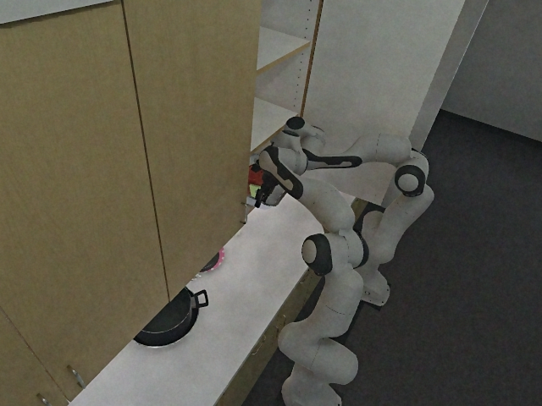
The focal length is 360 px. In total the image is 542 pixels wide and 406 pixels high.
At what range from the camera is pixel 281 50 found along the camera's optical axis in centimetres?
129.7

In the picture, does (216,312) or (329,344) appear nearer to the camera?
(329,344)

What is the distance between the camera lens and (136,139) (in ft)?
2.55

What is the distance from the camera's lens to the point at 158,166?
0.88m

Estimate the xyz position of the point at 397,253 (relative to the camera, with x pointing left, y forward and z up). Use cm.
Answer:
(-107.8, 310.4, -42.9)

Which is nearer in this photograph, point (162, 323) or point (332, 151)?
point (162, 323)

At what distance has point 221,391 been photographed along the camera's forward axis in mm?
1340

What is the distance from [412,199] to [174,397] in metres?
1.12

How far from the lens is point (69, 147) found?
0.64 m

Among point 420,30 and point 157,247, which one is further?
point 420,30

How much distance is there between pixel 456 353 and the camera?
2480 millimetres

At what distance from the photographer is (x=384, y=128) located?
4.827ft

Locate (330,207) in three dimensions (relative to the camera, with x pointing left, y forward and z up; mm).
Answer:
(-175, 1068, -14)

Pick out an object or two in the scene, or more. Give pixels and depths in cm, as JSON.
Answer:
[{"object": "cabinet door", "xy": [199, 113], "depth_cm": 92.8}, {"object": "wide pan", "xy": [191, 324], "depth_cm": 147.2}]

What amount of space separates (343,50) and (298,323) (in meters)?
0.99

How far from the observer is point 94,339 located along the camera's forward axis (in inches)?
37.29

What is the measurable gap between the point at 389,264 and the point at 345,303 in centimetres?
215.4

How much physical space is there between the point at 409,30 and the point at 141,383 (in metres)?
1.56
